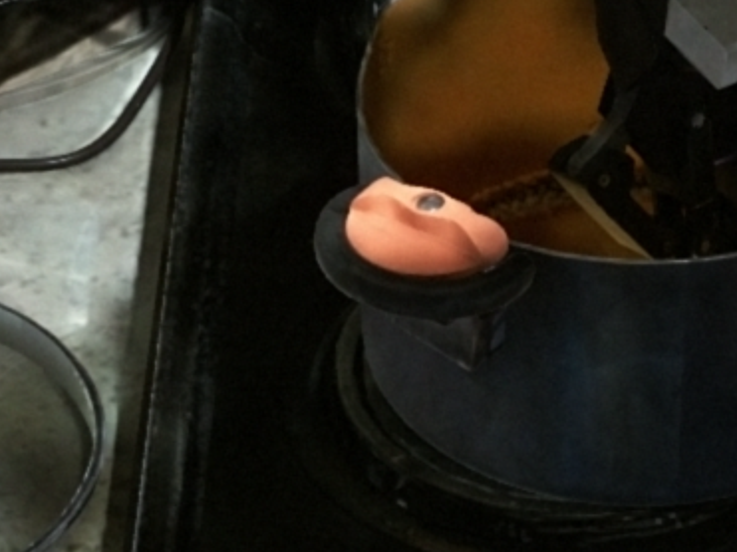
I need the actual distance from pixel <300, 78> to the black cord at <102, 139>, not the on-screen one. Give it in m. 0.10 metres
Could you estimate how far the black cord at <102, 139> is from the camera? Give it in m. The depth is 2.54 metres.
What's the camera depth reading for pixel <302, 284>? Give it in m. That's 2.39 metres.
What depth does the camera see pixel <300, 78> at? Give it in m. Looks like 2.51 metres.
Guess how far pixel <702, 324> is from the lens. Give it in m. About 2.18 metres from the camera.
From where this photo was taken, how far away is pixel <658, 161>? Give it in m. 2.25 metres or so.
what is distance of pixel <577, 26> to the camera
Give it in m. I'd estimate 2.36 metres.
